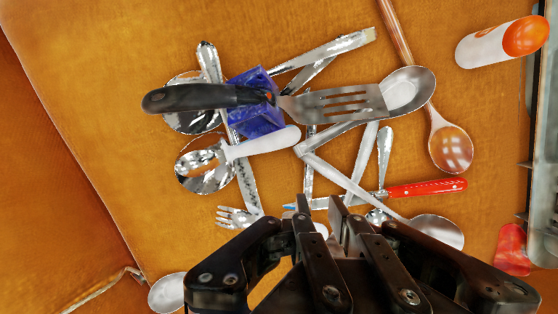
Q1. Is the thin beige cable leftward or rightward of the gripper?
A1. Left.

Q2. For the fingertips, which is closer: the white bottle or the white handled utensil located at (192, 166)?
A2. The white handled utensil.

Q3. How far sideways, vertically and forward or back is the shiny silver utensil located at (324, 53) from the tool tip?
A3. Right by 1.4 centimeters, up by 13.2 centimeters and forward by 6.3 centimeters.

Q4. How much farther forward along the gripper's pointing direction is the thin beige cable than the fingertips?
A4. 8.6 centimeters.

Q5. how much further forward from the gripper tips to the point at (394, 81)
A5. 7.2 centimeters.

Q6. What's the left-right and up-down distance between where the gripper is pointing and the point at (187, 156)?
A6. Left by 11.8 centimeters and up by 3.4 centimeters.

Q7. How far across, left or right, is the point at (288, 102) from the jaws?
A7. Left by 2.2 centimeters.

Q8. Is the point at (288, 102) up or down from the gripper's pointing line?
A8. Up.

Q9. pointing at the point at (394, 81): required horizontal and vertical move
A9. Right by 9.1 centimeters and up by 10.7 centimeters.

